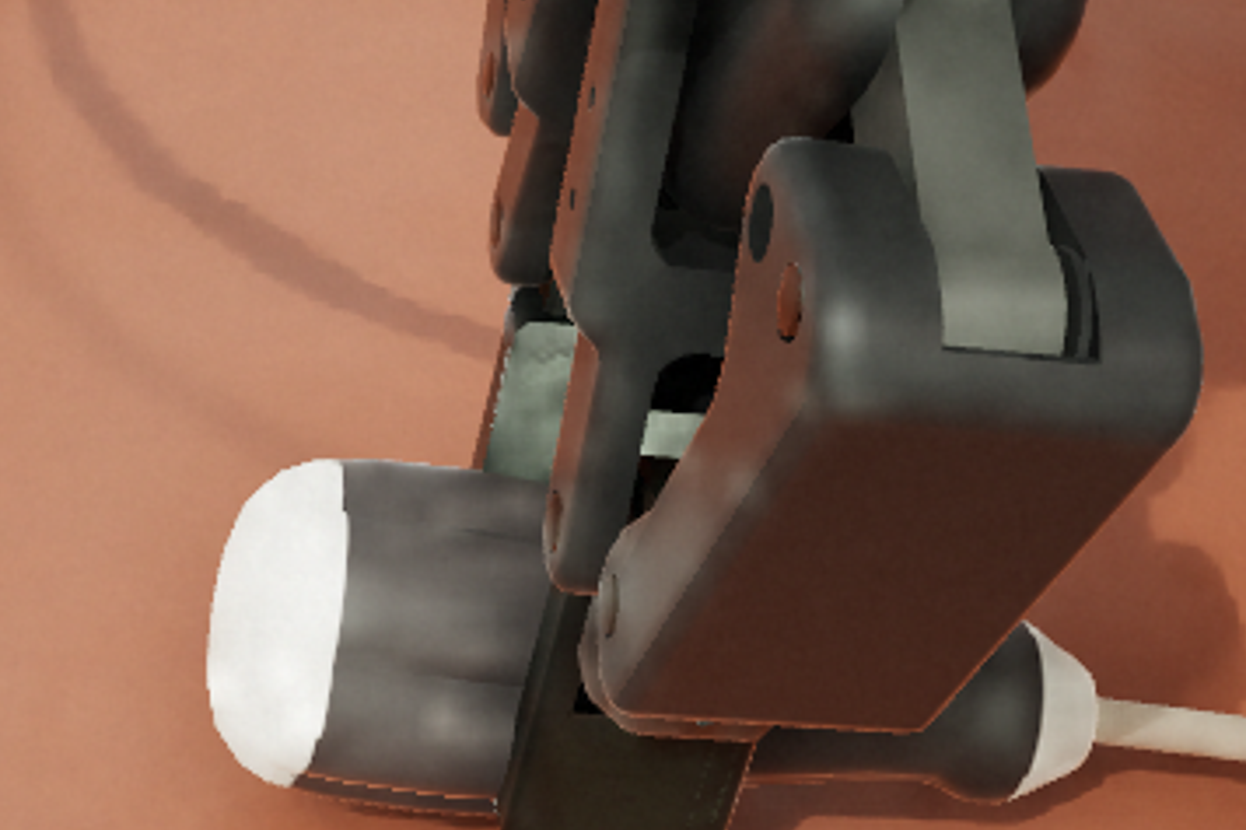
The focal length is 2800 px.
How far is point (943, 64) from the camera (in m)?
0.20
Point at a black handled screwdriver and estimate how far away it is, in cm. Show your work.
Pixel: (386, 677)
Endpoints: (352, 801), (400, 462)
Apparent size = √((400 - 352)² + (801 - 462)²) = 342 px
Actual size ≈ 3.3 cm
Distance from the camera = focal length × actual size / apparent size = 2800 × 3.3 / 342 = 27.0 cm
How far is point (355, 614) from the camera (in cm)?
26.2
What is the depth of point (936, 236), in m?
0.19
